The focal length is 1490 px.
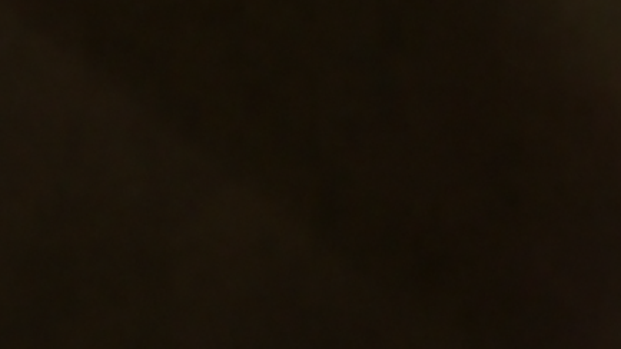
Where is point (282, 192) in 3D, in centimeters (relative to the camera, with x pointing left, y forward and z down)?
(0.2, 10.0, 0.1)

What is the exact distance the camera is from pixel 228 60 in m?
0.102

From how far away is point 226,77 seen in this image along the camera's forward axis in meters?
0.101

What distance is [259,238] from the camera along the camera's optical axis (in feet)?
0.324

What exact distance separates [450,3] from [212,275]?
0.084ft

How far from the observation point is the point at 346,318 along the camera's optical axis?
0.321ft

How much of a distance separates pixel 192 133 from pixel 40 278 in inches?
0.55

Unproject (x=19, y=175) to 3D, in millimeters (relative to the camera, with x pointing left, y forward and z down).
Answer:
(19, 98, 0)

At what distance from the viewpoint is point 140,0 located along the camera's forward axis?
0.102 metres

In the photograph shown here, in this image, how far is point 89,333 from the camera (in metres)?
0.096

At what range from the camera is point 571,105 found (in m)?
0.104

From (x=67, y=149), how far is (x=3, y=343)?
1.4 centimetres

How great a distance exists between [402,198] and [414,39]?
11 mm

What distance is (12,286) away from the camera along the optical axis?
9.6cm

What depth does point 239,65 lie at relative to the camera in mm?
102

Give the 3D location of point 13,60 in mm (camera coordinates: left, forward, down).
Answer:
(20, 100, -8)
